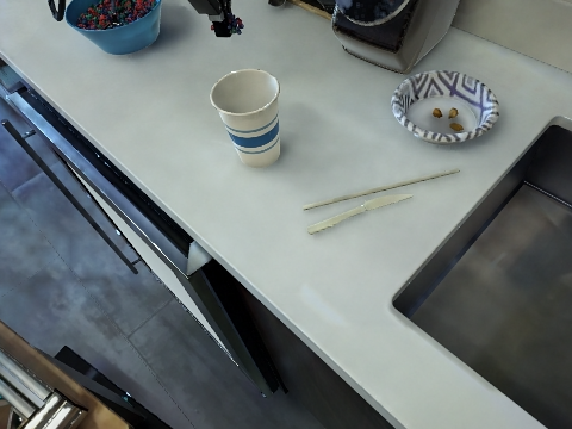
**Distance of the paper cup @ (x=242, y=100) from the lens (millimeters)? Spell it out.**
Six hundred four millimetres

**Can you tell how far the blue bowl @ (x=143, y=28) is from the camera (millimeters)? Spell it out.**
Seven hundred eighty-five millimetres

**How far is point (x=294, y=125) from where the picture was taken (millimeters)? Spell it out.**
Six hundred sixty-five millimetres

**whether point (x=57, y=246) is farther from the viewer than the beige knife @ (x=361, y=209)
Yes or no?**
Yes

**How much distance separates the camera from the patterned paper bowl @ (x=408, y=99) (millimeters)? Spell it out.**
Six hundred forty-six millimetres

**In this picture, how far from the camera is point (x=409, y=392) (millimeters)? Spell it out.**
Four hundred twenty-five millimetres

